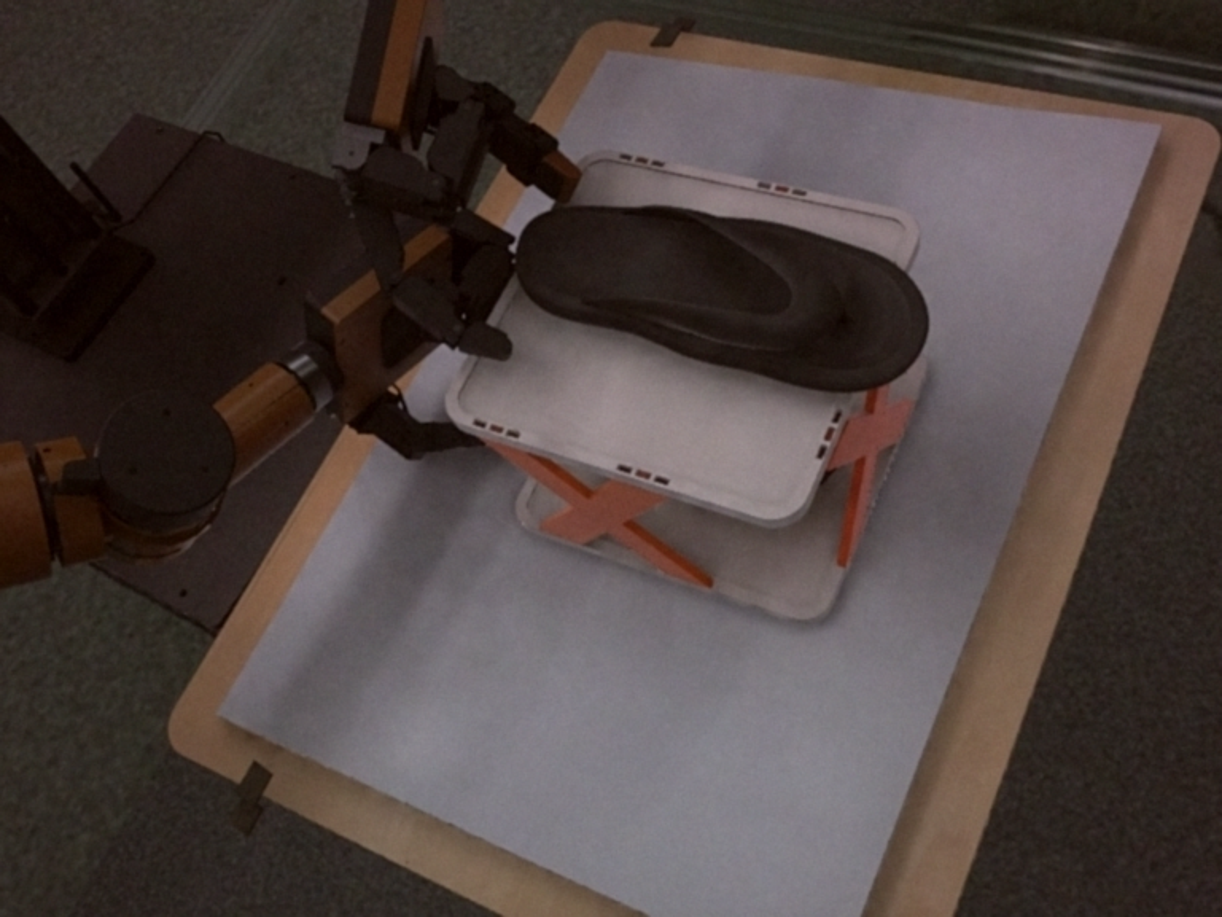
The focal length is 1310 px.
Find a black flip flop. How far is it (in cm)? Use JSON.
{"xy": [866, 306], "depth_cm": 81.8}
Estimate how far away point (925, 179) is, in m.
1.09
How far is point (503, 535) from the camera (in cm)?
102.1
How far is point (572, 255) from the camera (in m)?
0.88
